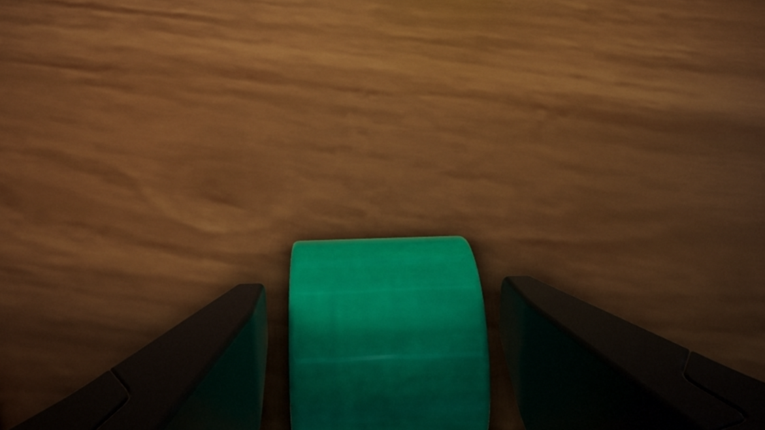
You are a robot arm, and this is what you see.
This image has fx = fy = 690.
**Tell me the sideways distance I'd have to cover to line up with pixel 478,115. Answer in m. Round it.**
Probably 0.02 meters to the right.

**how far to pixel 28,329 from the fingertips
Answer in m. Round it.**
It measures 0.06 meters.

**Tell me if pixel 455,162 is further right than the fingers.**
yes

